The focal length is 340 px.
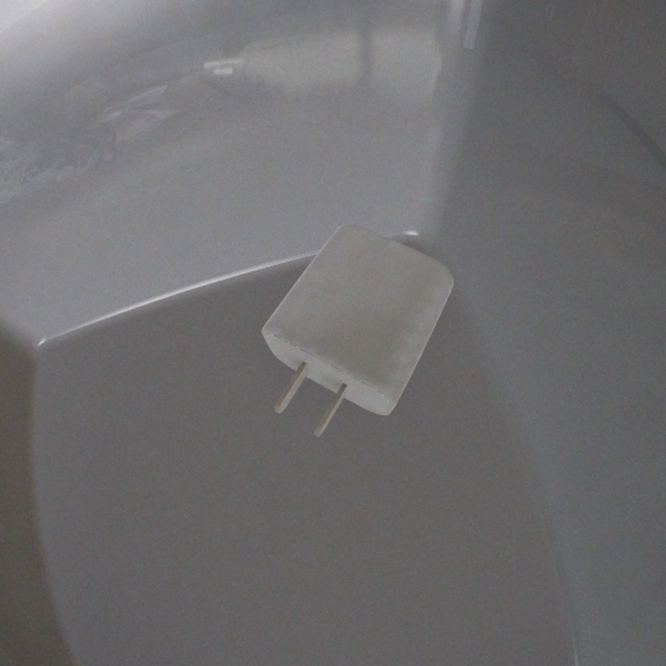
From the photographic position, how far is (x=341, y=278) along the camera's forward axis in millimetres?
91

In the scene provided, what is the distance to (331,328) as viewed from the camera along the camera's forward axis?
0.279ft

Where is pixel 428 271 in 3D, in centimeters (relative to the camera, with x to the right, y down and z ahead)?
(2.7, -1.8, 9.2)

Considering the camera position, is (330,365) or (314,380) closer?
(330,365)

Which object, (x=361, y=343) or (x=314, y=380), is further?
(x=314, y=380)

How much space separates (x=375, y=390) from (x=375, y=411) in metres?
0.020

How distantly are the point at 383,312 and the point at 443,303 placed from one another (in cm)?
2.0

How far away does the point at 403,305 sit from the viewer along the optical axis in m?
0.087

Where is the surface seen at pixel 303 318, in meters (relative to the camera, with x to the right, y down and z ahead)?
(-0.008, -0.004, 0.086)

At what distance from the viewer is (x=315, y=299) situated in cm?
8.9

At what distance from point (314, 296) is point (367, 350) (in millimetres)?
21

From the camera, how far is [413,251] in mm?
95

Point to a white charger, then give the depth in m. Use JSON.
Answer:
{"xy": [377, 289], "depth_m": 0.090}

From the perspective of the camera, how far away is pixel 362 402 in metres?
0.096

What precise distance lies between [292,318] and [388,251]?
0.034 meters

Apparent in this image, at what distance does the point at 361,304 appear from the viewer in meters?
0.088

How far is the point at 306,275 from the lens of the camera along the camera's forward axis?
94 mm
